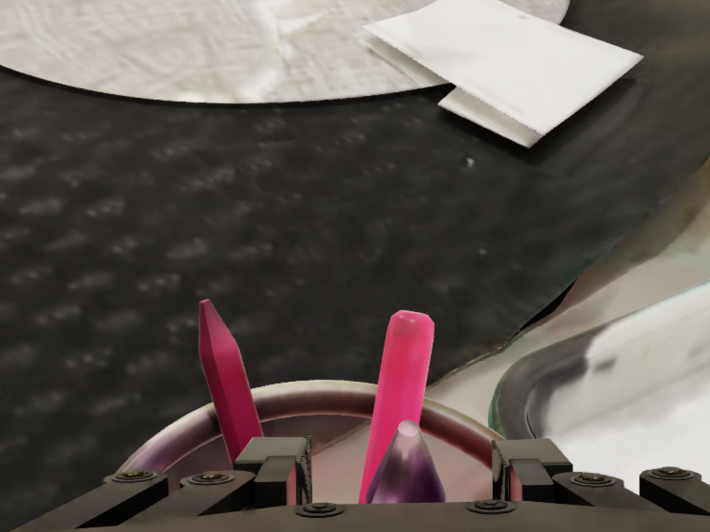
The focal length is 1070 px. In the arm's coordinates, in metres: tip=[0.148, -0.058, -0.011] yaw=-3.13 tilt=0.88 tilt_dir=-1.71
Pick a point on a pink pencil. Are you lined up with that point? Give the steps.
Pink pencil: pixel (240, 431)
Where the gripper would land, going straight down: below the picture
Error right in the picture ≈ -0.025 m
Error up in the picture ≈ 0.024 m
Picture right, in the arm's axes = (cos(yaw), sin(yaw)) = (cos(-3.13), sin(-3.13)) = (-1.000, -0.012)
Picture up, in the arm's axes = (-sin(yaw), cos(yaw)) = (0.012, -1.000)
Move = error right · picture right + error up · picture up = -0.025 · (-1.000, -0.012) + 0.024 · (0.012, -1.000) = (0.025, -0.024) m
New position = tip + move = (0.148, -0.058) + (0.025, -0.024) = (0.173, -0.082) m
Length of the move = √(0.025² + (-0.024)²) = 0.035 m
Lined up (within 0.02 m)? 0.035 ≥ 0.02, so no
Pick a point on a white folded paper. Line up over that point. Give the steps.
White folded paper: pixel (504, 72)
Where the gripper would land, going straight down: below the picture
Error right in the picture ≈ 0.065 m
Error up in the picture ≈ 0.295 m
Picture right, in the arm's axes = (cos(yaw), sin(yaw)) = (cos(-3.13), sin(-3.13)) = (-1.000, -0.012)
Picture up, in the arm's axes = (-sin(yaw), cos(yaw)) = (0.012, -1.000)
Move = error right · picture right + error up · picture up = 0.065 · (-1.000, -0.012) + 0.295 · (0.012, -1.000) = (-0.061, -0.296) m
New position = tip + move = (0.148, -0.058) + (-0.061, -0.296) = (0.087, -0.354) m
Length of the move = √((-0.061)² + (-0.296)²) = 0.302 m
Lined up before the move (within 0.02 m)? 0.302 ≥ 0.02, so no
